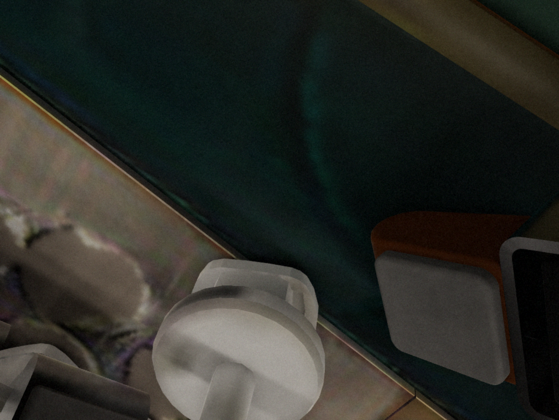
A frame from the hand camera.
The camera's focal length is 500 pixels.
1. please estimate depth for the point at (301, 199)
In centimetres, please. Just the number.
11.6
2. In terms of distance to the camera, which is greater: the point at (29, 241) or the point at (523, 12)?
point at (523, 12)
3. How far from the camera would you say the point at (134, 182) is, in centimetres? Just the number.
11.6
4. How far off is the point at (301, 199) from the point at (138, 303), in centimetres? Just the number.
5.4
